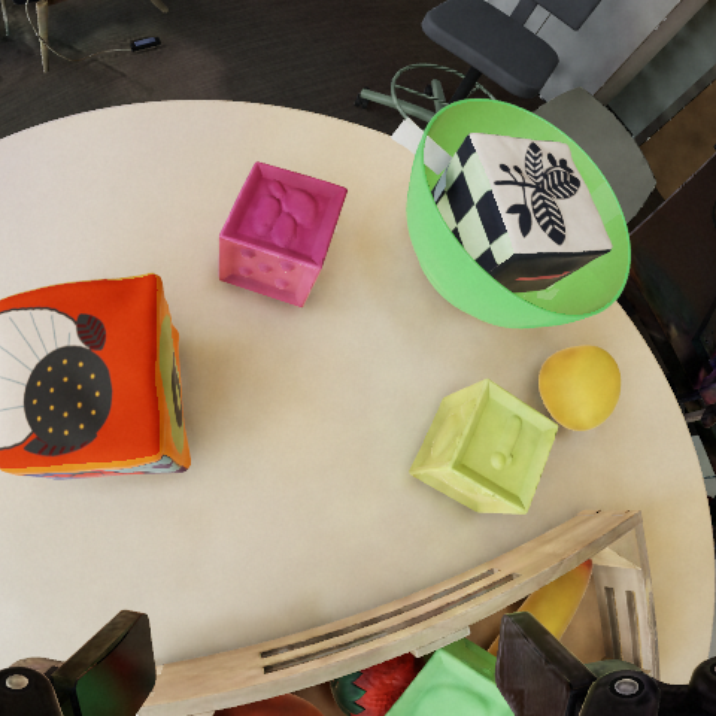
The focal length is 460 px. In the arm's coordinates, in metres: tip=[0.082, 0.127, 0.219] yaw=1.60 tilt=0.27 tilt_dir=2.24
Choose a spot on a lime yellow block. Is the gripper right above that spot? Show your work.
Lime yellow block: pixel (510, 443)
Going straight down, the gripper lands at: (273, 557)
Offset right in the image ~ 0.115 m
Offset up in the image ~ 0.059 m
Image right, in the arm's axes = (cos(yaw), sin(yaw)) = (cos(1.60), sin(1.60)) = (-0.029, 1.000)
Image up, in the arm's axes = (-sin(yaw), cos(yaw)) = (-1.000, -0.029)
Move = offset right * image right + offset up * image up = 0.115 * (-0.029, 1.000) + 0.059 * (-1.000, -0.029) = (-0.062, 0.113) m
New position = tip + move = (0.082, 0.127) + (-0.062, 0.113) = (0.020, 0.240) m
Length of the move = sqrt((-0.062)**2 + 0.113**2) = 0.129 m
Lined up (within 0.02 m)? 0.129 >= 0.02, so no
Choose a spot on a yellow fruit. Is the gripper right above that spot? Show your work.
Yellow fruit: pixel (592, 388)
Going straight down, the gripper lands at: (273, 557)
Offset right in the image ~ 0.186 m
Offset up in the image ~ 0.091 m
Image right, in the arm's axes = (cos(yaw), sin(yaw)) = (cos(1.60), sin(1.60)) = (-0.029, 1.000)
Image up, in the arm's axes = (-sin(yaw), cos(yaw)) = (-1.000, -0.029)
Move = offset right * image right + offset up * image up = 0.186 * (-0.029, 1.000) + 0.091 * (-1.000, -0.029) = (-0.096, 0.183) m
New position = tip + move = (0.082, 0.127) + (-0.096, 0.183) = (-0.014, 0.310) m
Length of the move = sqrt((-0.096)**2 + 0.183**2) = 0.207 m
Lined up (within 0.02 m)? 0.207 >= 0.02, so no
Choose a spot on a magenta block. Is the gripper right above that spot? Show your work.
Magenta block: pixel (279, 240)
Going straight down, the gripper lands at: (273, 557)
Offset right in the image ~ -0.005 m
Offset up in the image ~ 0.159 m
Image right, in the arm's axes = (cos(yaw), sin(yaw)) = (cos(1.60), sin(1.60)) = (-0.029, 1.000)
Image up, in the arm's axes = (-sin(yaw), cos(yaw)) = (-1.000, -0.029)
Move = offset right * image right + offset up * image up = -0.005 * (-0.029, 1.000) + 0.159 * (-1.000, -0.029) = (-0.159, -0.010) m
New position = tip + move = (0.082, 0.127) + (-0.159, -0.010) = (-0.077, 0.117) m
Length of the move = sqrt((-0.159)**2 + (-0.010)**2) = 0.159 m
Lined up (within 0.02 m)? 0.159 >= 0.02, so no
